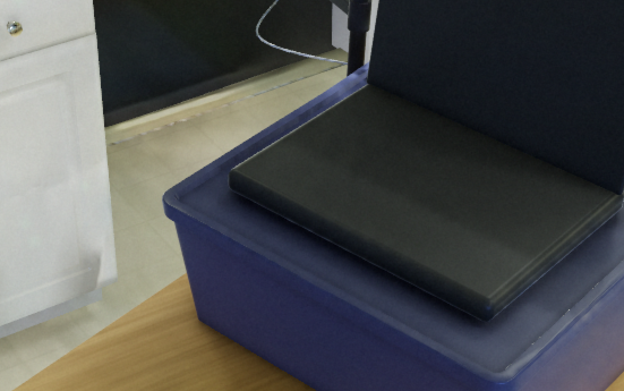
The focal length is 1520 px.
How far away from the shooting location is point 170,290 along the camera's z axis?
197.6cm

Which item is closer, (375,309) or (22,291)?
(375,309)

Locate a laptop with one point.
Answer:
(459, 185)

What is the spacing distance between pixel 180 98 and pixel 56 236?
3.438ft

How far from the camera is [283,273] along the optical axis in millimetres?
1704

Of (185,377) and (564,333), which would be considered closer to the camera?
(564,333)

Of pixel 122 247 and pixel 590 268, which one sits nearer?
pixel 590 268

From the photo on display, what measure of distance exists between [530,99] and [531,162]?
0.253ft

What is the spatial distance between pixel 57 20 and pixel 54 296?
0.637 m

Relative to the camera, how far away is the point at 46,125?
9.622ft

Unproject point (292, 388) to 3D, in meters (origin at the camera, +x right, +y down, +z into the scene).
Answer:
(-0.023, 0.233, 1.830)

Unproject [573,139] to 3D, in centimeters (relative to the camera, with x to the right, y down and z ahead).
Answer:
(31.0, -6.6, 180.5)

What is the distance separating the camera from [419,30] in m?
1.898

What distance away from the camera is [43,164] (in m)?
2.976

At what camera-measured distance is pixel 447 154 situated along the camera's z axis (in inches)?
72.77

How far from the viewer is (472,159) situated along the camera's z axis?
1.842 m

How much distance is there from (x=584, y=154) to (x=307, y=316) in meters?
0.383

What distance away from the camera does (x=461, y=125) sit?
6.245 feet
